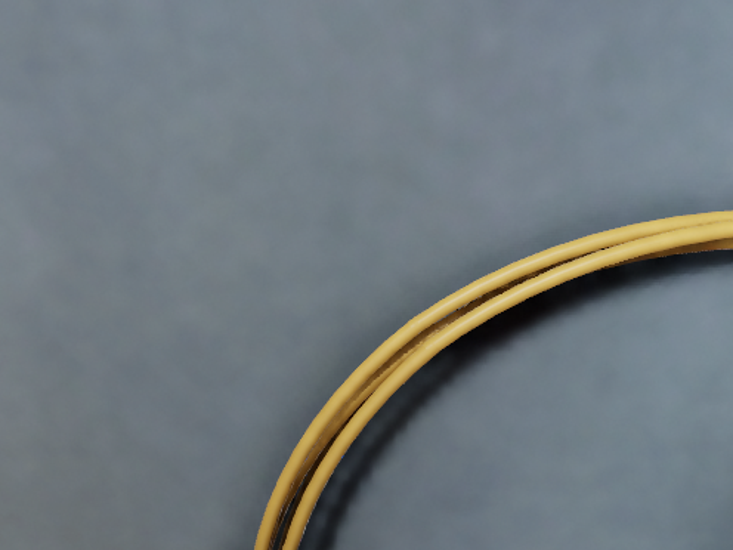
* **camera range to the coiled strands at 553,263:** 12.0 cm
* **camera range to the spot at 223,275:** 12.5 cm
* **camera range to the spot at 256,5:** 11.1 cm
